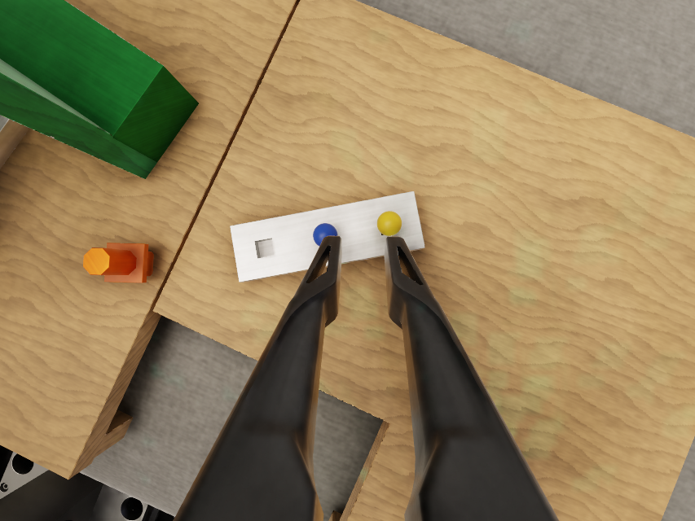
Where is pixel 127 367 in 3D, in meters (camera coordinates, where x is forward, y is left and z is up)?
(0.132, 0.098, -0.048)

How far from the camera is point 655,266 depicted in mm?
119

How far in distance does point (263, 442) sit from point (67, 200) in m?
0.153

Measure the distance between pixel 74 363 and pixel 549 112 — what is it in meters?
0.235

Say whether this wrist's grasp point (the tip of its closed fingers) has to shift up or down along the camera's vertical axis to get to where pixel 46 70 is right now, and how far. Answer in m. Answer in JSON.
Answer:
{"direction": "up", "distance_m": 0.064}

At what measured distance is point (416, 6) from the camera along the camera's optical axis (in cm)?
14.9

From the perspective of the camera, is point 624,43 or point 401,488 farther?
point 624,43

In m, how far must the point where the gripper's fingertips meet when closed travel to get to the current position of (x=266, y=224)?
0.047

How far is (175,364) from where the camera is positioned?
152 mm

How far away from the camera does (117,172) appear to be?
132mm

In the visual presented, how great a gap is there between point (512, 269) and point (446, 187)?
45mm

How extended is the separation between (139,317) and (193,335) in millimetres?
28

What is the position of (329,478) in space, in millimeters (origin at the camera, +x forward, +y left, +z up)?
(153, 9, -115)

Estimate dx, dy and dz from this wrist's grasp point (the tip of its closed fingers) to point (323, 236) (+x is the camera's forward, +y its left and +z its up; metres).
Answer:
(0.014, 0.015, 0.002)

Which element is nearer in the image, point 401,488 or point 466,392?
point 466,392

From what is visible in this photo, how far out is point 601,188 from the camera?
0.400 ft

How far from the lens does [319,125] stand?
12.9 cm

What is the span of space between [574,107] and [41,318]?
0.827ft

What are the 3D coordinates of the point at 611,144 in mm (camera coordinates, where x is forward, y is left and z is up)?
(123, -114, 50)

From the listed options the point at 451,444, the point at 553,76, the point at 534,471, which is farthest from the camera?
the point at 553,76

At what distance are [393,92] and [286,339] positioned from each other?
0.117 m

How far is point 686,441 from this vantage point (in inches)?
4.54

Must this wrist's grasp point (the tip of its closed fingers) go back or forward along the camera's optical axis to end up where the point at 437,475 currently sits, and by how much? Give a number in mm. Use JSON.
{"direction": "back", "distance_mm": 54}

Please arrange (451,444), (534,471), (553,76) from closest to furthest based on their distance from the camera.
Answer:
(451,444)
(534,471)
(553,76)

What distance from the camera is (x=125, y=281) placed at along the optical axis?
119 mm

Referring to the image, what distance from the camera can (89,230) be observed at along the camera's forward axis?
0.432 ft
